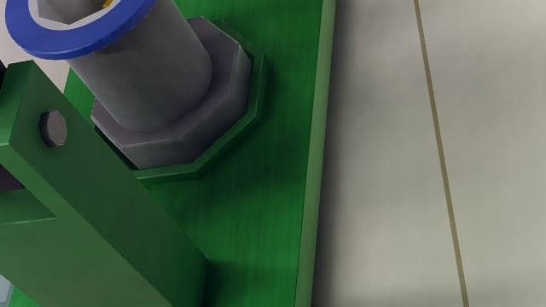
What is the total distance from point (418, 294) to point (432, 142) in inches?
1.75

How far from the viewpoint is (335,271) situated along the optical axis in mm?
265

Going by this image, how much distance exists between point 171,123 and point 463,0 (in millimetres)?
92

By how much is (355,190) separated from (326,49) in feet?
0.15

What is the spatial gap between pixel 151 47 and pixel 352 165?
6.4 cm

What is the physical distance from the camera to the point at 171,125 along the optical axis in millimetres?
280

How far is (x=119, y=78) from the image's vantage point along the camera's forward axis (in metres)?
0.26

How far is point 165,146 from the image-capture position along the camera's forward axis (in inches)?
11.00

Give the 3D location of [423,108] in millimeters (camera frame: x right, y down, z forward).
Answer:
(41, -12, 284)

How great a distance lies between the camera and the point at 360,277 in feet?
0.86

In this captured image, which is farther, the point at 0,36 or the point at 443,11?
the point at 0,36

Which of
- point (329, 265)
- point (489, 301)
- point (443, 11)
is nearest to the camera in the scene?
point (489, 301)

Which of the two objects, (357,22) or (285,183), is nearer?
(285,183)

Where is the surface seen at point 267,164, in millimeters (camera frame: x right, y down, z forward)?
(-1, 3, 276)

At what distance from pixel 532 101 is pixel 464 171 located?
0.03 meters

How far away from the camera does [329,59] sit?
11.88 inches

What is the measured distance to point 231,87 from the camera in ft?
0.92

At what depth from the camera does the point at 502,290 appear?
0.807 feet

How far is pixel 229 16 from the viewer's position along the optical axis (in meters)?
0.31

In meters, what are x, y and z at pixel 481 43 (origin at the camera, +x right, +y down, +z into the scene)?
(0.058, -0.031, 0.289)

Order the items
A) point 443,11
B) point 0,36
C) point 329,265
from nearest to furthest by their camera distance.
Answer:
point 329,265
point 443,11
point 0,36

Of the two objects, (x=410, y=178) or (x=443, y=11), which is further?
(x=443, y=11)

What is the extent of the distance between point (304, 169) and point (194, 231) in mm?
33
